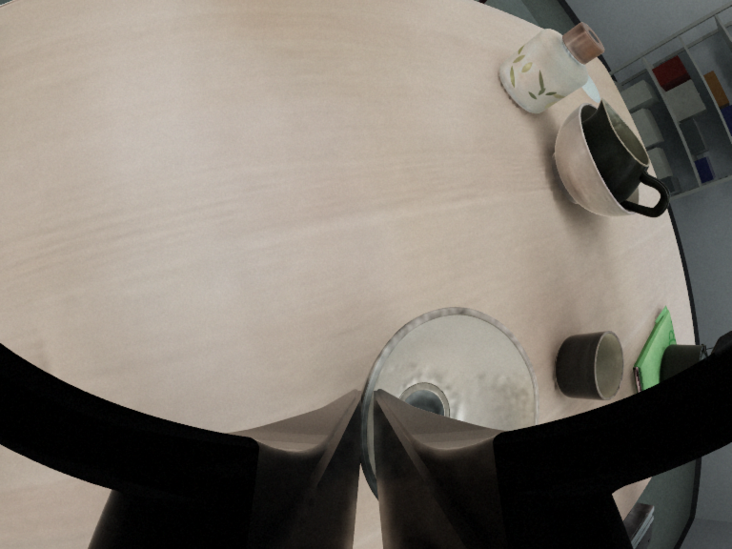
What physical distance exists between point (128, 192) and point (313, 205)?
10.4cm

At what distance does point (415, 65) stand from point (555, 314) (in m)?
0.240

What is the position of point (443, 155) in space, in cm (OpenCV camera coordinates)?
(5.7, -8.7, 24.6)

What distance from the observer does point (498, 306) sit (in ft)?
0.790

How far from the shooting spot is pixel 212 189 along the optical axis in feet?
0.567

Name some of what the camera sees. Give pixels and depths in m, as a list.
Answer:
- light grey bowl (576,164): 0.258 m
- green folded cloth (650,362): 0.325 m
- small dark cup (579,363): 0.230 m
- white bottle (543,87): 0.272 m

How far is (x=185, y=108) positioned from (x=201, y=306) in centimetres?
11.7

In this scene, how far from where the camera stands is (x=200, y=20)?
0.184m

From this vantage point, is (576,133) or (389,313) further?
(576,133)

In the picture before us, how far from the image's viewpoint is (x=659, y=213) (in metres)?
0.236

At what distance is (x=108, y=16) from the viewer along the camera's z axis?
0.154 m

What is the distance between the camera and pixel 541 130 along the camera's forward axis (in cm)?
31.7

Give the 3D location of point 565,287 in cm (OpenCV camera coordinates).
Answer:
(17.9, 1.2, 28.2)

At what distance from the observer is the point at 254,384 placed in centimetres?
16.4

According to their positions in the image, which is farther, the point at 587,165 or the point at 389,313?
the point at 587,165

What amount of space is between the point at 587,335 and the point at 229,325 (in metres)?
0.259

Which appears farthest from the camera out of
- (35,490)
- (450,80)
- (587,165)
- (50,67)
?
(450,80)

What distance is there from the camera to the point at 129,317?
144mm
